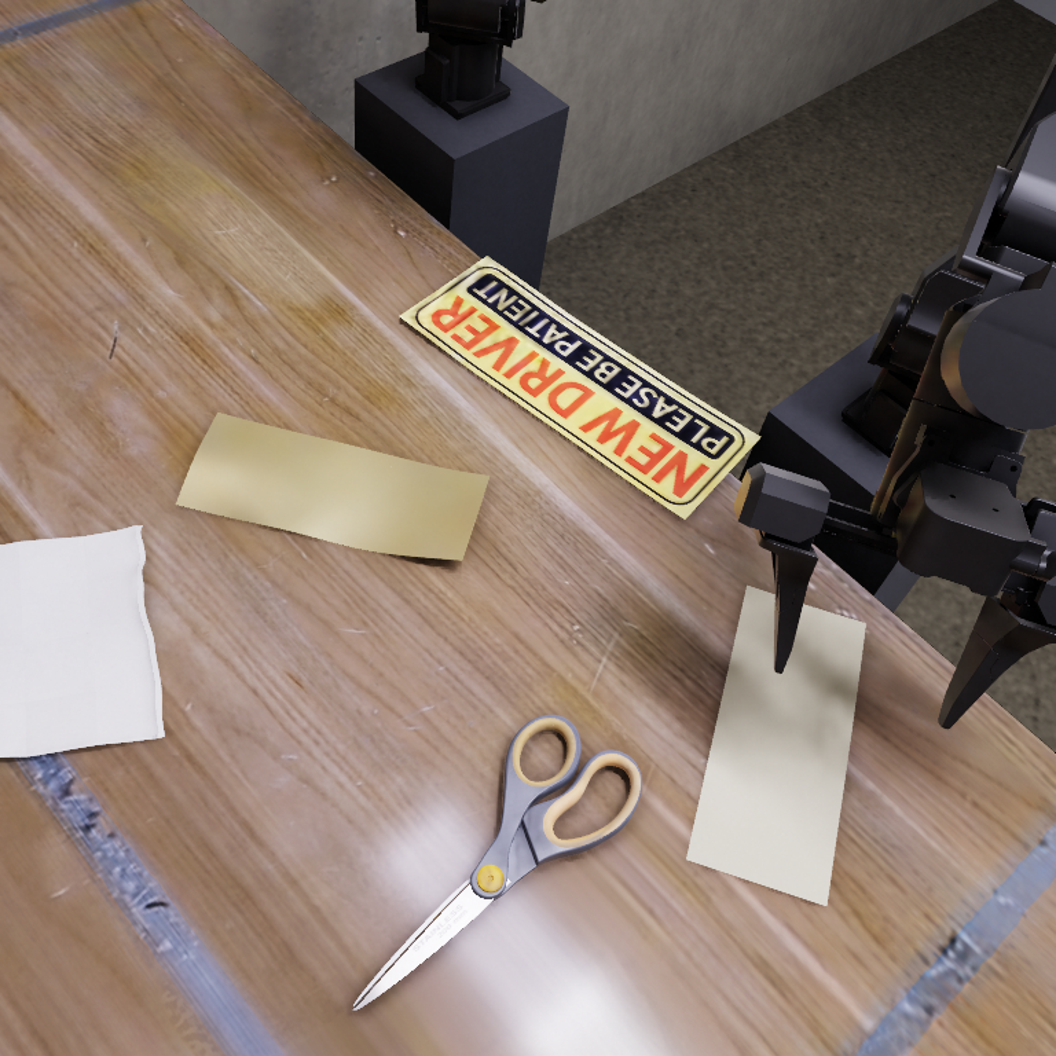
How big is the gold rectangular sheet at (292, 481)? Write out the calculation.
True size ≈ 19.0 cm
Endpoints: (194, 458), (474, 524)
Apparent size = √((474 − 194)² + (524 − 458)²) = 288 px
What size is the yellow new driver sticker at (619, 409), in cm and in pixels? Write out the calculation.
True size ≈ 26.4 cm
Endpoints: (438, 289), (723, 478)
Apparent size = √((723 − 438)² + (478 − 289)²) = 342 px
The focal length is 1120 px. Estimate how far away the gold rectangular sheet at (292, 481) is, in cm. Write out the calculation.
Depth = focal length × true size / apparent size = 1120 × 19.0 / 288 = 73.9 cm
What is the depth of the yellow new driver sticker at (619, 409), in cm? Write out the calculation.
Depth = focal length × true size / apparent size = 1120 × 26.4 / 342 = 86.5 cm
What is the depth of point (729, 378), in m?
2.07
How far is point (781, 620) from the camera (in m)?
0.58
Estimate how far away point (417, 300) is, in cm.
85.9
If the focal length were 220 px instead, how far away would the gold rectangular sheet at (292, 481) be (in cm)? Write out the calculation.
Depth = focal length × true size / apparent size = 220 × 19.0 / 288 = 14.5 cm
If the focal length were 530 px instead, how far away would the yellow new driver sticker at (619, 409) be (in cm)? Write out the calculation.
Depth = focal length × true size / apparent size = 530 × 26.4 / 342 = 40.9 cm
